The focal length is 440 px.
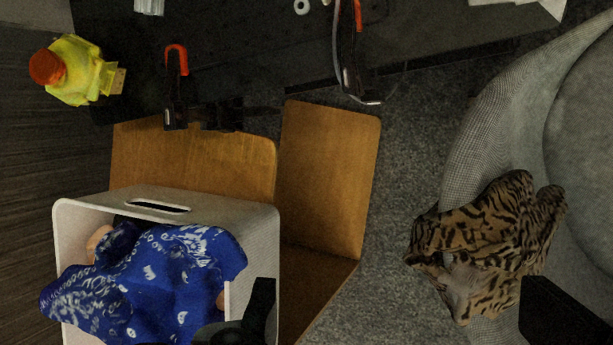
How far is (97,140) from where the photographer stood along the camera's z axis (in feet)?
2.972

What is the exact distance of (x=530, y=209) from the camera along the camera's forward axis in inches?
18.35

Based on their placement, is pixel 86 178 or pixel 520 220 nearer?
pixel 520 220

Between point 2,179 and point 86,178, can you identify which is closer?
point 2,179

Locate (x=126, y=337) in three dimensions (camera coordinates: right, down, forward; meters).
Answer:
(-0.237, 0.217, 0.576)

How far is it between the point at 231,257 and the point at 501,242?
27.8cm

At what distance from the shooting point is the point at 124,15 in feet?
1.911

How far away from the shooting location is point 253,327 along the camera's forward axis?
117 mm

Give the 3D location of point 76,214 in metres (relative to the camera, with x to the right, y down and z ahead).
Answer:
(-0.339, 0.062, 0.644)

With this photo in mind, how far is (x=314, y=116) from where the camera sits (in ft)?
4.278

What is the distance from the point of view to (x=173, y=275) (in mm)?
526

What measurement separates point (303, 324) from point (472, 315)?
24.06 inches

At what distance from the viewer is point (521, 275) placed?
17.21 inches

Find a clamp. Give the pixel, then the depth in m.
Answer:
(366,87), 0.485 m

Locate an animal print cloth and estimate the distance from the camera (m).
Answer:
(496, 259), 0.399 m

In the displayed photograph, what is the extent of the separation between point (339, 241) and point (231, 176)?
71.9 cm

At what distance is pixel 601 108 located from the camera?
0.651m

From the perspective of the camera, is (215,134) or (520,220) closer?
(520,220)

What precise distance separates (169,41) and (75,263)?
36.3cm
